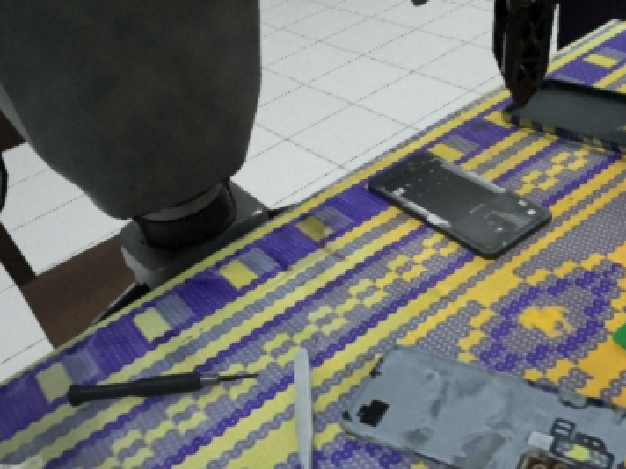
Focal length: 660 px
how far between the black rectangular slab seen at [500, 223] and the black phone case seen at [575, 111]
198 millimeters
What depth does the camera see the gray phone cover seen at [410, 411] at?
389 millimeters
the depth at the black phone case seen at [575, 111]?
626 millimeters
Need depth of the point at [157, 192] from the camera.
553 millimeters
Tell me the distance between the camera and the point at [614, 113].
609 millimeters
What is the depth separation between the black rectangular slab seen at [500, 223] and the point at [113, 239], the farther of the two?
731 millimeters
How far does the point at [452, 411] lie from the point of view of this shot?
381 millimeters
